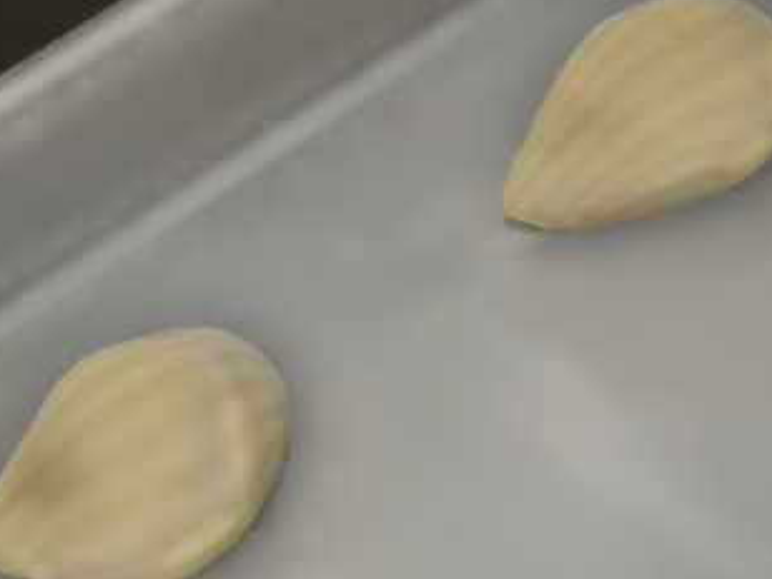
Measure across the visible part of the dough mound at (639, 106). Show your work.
True size ≈ 2.5 cm
Endpoints: (610, 17), (673, 207)
Apparent size = √((673 − 610)² + (207 − 17)²) = 200 px
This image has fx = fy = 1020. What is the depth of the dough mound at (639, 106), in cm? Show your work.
Depth = focal length × true size / apparent size = 1020 × 2.5 / 200 = 12.8 cm
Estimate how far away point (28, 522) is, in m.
0.116
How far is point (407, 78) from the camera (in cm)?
15.5
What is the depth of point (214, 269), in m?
0.144
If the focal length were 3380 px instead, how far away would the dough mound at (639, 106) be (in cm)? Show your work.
Depth = focal length × true size / apparent size = 3380 × 2.5 / 200 = 42.2 cm
